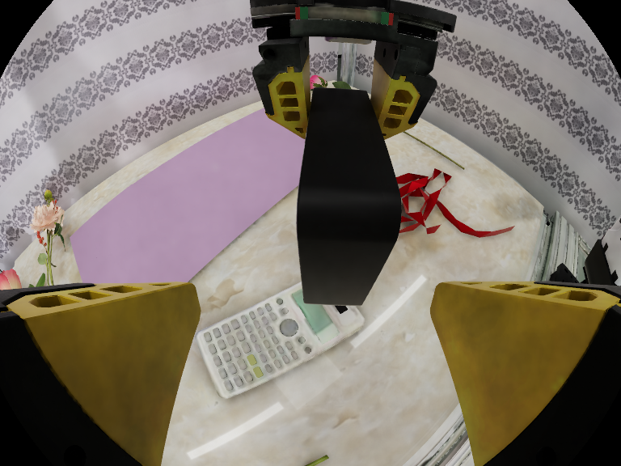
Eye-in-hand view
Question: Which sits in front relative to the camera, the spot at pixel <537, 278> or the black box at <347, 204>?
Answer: the black box at <347, 204>

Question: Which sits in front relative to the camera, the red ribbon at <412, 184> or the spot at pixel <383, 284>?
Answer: the spot at pixel <383, 284>

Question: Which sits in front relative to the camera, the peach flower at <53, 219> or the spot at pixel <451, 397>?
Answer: the spot at pixel <451, 397>

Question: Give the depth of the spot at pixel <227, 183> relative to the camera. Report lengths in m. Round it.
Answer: 0.36 m

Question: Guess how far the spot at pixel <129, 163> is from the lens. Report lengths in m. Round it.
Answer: 0.43 m

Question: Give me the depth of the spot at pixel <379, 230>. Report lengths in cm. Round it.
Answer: 9 cm

